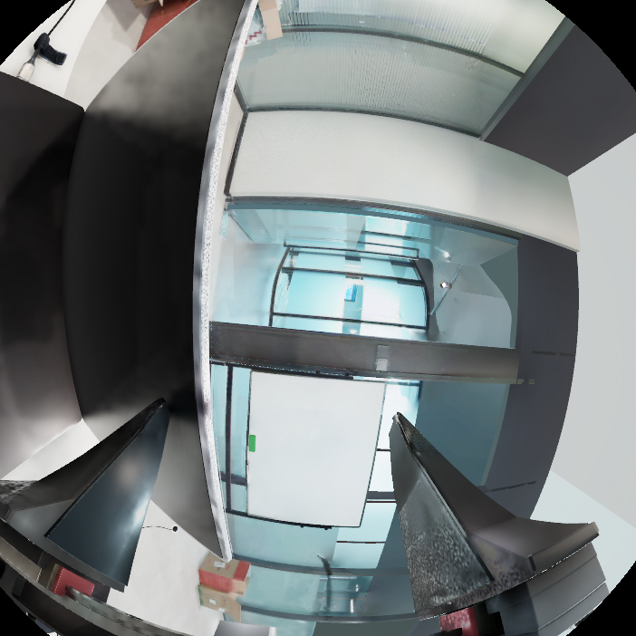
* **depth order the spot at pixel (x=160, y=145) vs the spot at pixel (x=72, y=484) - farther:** spot at pixel (x=160, y=145)
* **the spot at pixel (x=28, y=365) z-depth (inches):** 6
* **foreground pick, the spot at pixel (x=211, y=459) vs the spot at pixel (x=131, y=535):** spot at pixel (x=131, y=535)
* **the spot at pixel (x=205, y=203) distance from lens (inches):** 3
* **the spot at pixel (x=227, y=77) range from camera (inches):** 3
